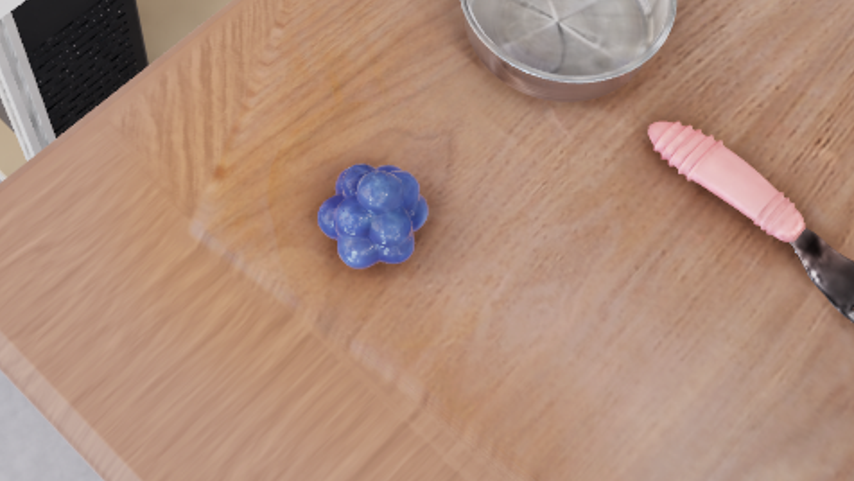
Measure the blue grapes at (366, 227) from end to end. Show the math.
True size: about 4.8 cm
Opposite edges: (348, 265), (397, 167)
Size in the image = sqrt((397 - 348)^2 + (265 - 167)^2) = 110 px
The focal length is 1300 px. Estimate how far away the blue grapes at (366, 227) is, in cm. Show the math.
Depth = focal length * true size / size in the image = 1300 * 4.8 / 110 = 56.7 cm
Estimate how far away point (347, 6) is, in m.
0.617
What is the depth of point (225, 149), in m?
0.577
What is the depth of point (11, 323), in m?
0.534
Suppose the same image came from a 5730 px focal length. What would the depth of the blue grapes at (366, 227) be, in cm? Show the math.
Depth = focal length * true size / size in the image = 5730 * 4.8 / 110 = 250.0 cm
